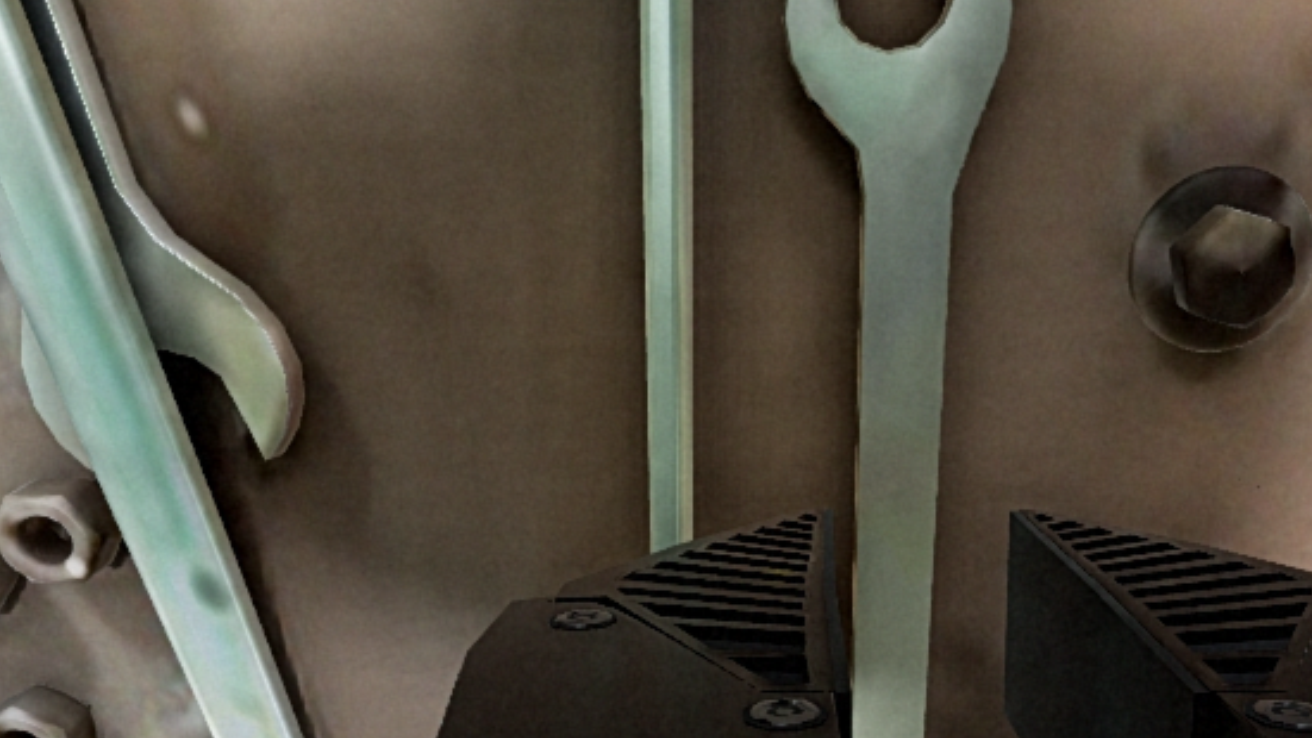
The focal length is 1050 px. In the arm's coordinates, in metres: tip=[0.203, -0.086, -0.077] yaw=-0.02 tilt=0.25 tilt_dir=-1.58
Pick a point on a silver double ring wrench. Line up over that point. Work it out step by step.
Silver double ring wrench: at (146, 482)
Going straight down, the gripper lands at: (905, 543)
Error right in the image ≈ -0.105 m
Error up in the image ≈ 0.012 m
Image right, in the arm's axes = (cos(yaw), sin(yaw)) = (cos(-0.02), sin(-0.02)) = (1.000, -0.020)
Image up, in the arm's axes = (-sin(yaw), cos(yaw)) = (0.020, 1.000)
Move = error right × image right + error up × image up = -0.105 × (1.000, -0.020) + 0.012 × (0.020, 1.000) = (-0.105, 0.014) m
New position = tip + move = (0.203, -0.086) + (-0.105, 0.014) = (0.098, -0.072) m
Length of the move = √((-0.105)² + 0.014²) = 0.106 m
Lined up before the move (within 0.02 m)? 0.106 ≥ 0.02, so no
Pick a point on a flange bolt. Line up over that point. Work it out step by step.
Flange bolt: at (1251, 248)
Going straight down, the gripper lands at: (905, 543)
Error right in the image ≈ 0.043 m
Error up in the image ≈ 0.043 m
Image right, in the arm's axes = (cos(yaw), sin(yaw)) = (cos(-0.02), sin(-0.02)) = (1.000, -0.020)
Image up, in the arm's axes = (-sin(yaw), cos(yaw)) = (0.020, 1.000)
Move = error right × image right + error up × image up = 0.043 × (1.000, -0.020) + 0.043 × (0.020, 1.000) = (0.044, 0.042) m
New position = tip + move = (0.203, -0.086) + (0.044, 0.042) = (0.247, -0.044) m
Length of the move = √(0.044² + 0.042²) = 0.061 m
Lined up before the move (within 0.02 m)? 0.061 ≥ 0.02, so no
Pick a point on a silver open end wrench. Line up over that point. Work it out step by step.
Silver open end wrench: at (901, 172)
Going straight down, the gripper lands at: (905, 543)
Error right in the image ≈ -0.002 m
Error up in the image ≈ 0.052 m
Image right, in the arm's axes = (cos(yaw), sin(yaw)) = (cos(-0.02), sin(-0.02)) = (1.000, -0.020)
Image up, in the arm's axes = (-sin(yaw), cos(yaw)) = (0.020, 1.000)
Move = error right × image right + error up × image up = -0.002 × (1.000, -0.020) + 0.052 × (0.020, 1.000) = (-0.001, 0.052) m
New position = tip + move = (0.203, -0.086) + (-0.001, 0.052) = (0.202, -0.034) m
Length of the move = √((-0.001)² + 0.052²) = 0.052 m
Lined up before the move (within 0.02 m)? 0.052 ≥ 0.02, so no
